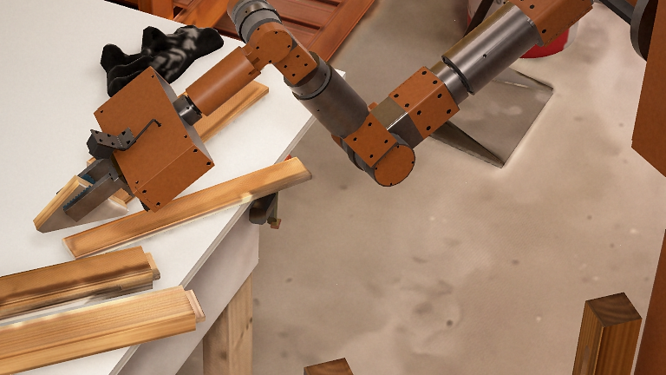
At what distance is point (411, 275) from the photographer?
327.3 centimetres

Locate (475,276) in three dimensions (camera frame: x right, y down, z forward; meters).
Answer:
(0.274, 0.171, 3.278)

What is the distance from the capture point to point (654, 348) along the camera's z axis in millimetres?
2216

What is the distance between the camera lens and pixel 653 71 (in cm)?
201.4

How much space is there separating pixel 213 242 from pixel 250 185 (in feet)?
0.33

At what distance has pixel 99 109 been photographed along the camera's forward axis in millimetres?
1977

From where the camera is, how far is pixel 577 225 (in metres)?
3.41

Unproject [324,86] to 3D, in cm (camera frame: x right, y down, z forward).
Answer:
(-1.0, -11.9, 201.2)

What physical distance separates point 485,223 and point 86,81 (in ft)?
4.35

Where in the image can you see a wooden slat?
(126, 226)

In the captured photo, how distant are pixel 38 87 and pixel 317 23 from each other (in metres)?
1.48

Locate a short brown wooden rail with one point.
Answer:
(56,290)

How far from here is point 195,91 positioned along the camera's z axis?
1.91 metres

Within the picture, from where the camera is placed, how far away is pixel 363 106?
6.778 ft

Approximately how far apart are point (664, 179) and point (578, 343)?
1772 mm

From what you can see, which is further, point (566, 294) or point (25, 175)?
point (566, 294)

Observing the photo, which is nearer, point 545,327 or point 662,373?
point 662,373

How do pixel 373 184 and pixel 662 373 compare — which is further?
pixel 373 184

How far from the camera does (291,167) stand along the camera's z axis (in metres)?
2.11

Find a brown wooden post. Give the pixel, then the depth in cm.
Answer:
(601,332), 175.7 cm

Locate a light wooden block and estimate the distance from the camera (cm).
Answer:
(51, 218), 193.8 cm
